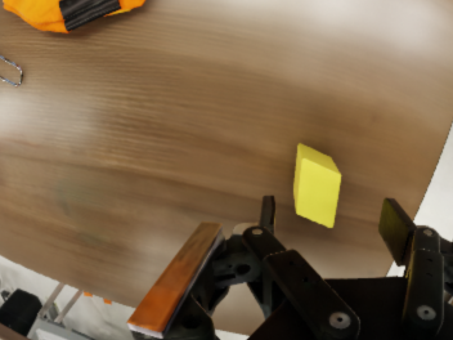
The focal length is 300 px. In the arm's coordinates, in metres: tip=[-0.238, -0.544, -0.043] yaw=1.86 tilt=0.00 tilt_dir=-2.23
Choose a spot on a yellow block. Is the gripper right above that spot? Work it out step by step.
Yellow block: pixel (317, 166)
Going straight down, the gripper lands at: (322, 191)
Gap right in the image ≈ -0.004 m
Gap up in the image ≈ 0.017 m
Image right, in the arm's axes = (cos(yaw), sin(yaw)) = (cos(1.86), sin(1.86)) = (-0.285, 0.958)
Image up, in the arm's axes = (-sin(yaw), cos(yaw)) = (-0.958, -0.285)
Move = gap right × image right + gap up × image up = -0.004 × (-0.285, 0.958) + 0.017 × (-0.958, -0.285) = (-0.015, -0.009) m
New position = tip + move = (-0.238, -0.544) + (-0.015, -0.009) = (-0.253, -0.553) m
Length of the move = √((-0.015)² + (-0.009)²) = 0.017 m
Lined up (within 0.02 m)? 0.017 < 0.02, so yes
